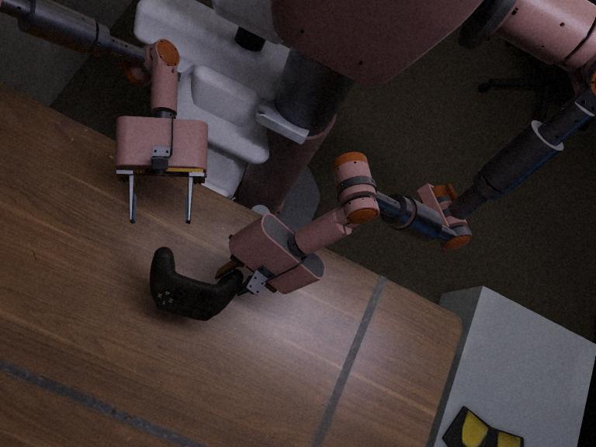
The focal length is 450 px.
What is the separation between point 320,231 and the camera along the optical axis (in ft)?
2.171

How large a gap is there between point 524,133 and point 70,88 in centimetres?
175.6

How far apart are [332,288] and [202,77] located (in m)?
0.595

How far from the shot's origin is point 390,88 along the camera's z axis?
2.190 metres

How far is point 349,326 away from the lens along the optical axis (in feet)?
3.160

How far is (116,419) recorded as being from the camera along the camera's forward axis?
824mm

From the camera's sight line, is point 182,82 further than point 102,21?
No

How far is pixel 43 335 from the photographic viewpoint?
2.726 feet

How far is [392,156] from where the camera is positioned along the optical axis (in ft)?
6.882

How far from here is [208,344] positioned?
0.891 meters

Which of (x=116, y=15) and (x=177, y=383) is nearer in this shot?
(x=177, y=383)

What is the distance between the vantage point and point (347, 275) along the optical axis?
990 mm

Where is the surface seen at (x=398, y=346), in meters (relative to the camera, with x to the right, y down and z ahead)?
(0.219, 0.267, 0.976)

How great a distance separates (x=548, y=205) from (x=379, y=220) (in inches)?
35.89

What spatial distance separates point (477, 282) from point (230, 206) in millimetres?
1466

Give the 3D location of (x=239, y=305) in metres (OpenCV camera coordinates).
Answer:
(-0.120, 0.168, 0.923)

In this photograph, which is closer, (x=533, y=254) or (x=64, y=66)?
(x=64, y=66)
